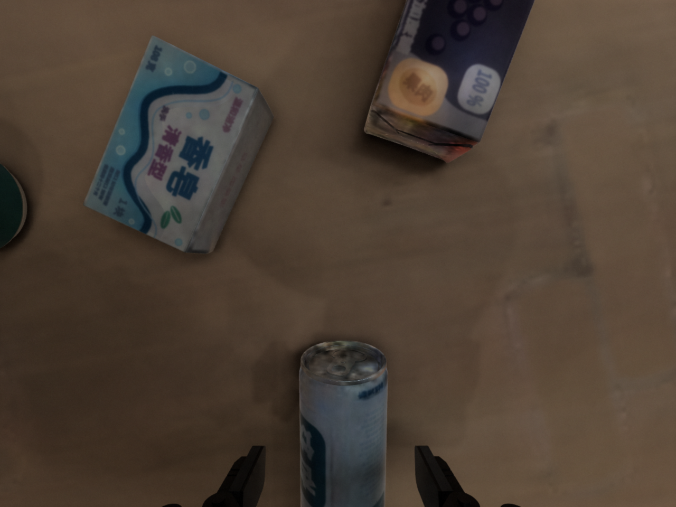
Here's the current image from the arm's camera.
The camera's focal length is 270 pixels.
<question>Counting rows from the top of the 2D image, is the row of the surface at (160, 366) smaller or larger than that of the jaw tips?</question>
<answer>smaller</answer>
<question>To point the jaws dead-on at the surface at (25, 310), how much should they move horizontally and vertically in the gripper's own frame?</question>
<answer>left by 216 mm, up by 83 mm</answer>
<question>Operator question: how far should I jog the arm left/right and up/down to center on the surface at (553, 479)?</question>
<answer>right by 155 mm, down by 40 mm</answer>
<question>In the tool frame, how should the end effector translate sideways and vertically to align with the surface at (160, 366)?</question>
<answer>left by 125 mm, up by 44 mm</answer>
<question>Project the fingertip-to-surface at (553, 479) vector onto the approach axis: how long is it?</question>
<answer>42 mm</answer>
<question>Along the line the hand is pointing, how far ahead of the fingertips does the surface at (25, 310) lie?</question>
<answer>17 mm</answer>
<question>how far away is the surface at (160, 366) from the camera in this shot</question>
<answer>190 mm</answer>
